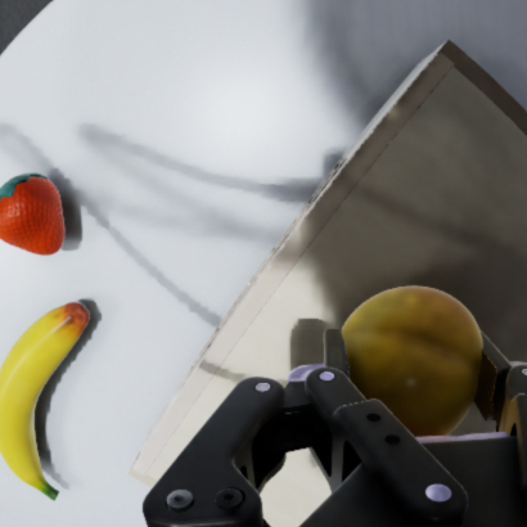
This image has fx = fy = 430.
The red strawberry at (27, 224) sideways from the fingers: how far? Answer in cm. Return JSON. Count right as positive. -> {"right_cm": -18.7}
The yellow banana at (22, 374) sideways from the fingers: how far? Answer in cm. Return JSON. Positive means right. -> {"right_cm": -22.1}
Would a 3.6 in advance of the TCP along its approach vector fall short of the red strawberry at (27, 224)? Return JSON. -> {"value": false}
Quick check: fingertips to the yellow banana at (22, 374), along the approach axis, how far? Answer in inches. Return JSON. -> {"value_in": 1.7}
